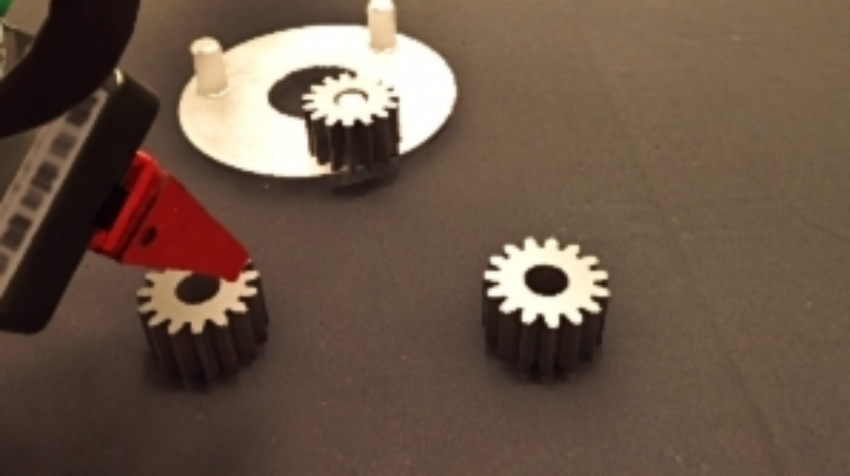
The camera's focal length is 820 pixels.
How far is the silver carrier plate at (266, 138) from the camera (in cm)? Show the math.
Actual size ≈ 13.6 cm
Edges: (182, 133), (448, 71)
Size in the image = √((448 − 182)² + (133 − 71)²) = 273 px
Depth = focal length × actual size ÷ size in the image = 820 × 13.6 ÷ 273 = 40.8 cm
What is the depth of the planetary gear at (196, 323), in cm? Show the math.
Actual size ≈ 4.2 cm
Edges: (142, 329), (267, 317)
Size in the image = √((267 − 142)² + (329 − 317)²) = 126 px
Depth = focal length × actual size ÷ size in the image = 820 × 4.2 ÷ 126 = 27.3 cm
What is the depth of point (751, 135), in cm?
37.8
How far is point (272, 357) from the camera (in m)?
0.29
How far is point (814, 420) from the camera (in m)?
0.26
